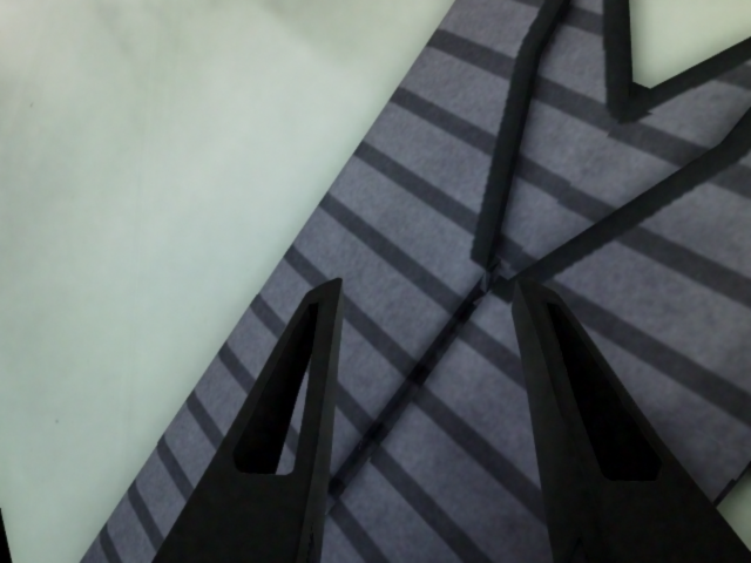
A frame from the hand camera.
Is the arm lined up on the spot at (x=317, y=109), give or take 2.6 cm? Yes or no?

No

What distance separates the spot at (x=555, y=265) from the camera, in centimetres? Number only.

17.5

Quick one: depth of the spot at (x=11, y=248), in centimetres? Number only.

39.0

How far must the jaws travel forward to reach the level of the spot at (x=317, y=109), in centimetres? Number only.

15.8

Sideways move to line up with the spot at (x=11, y=248), please. Report lengths in centimetres.

27.0 to the left

Sideways adjustment for the spot at (x=555, y=265), in centimetres?

4.2 to the right

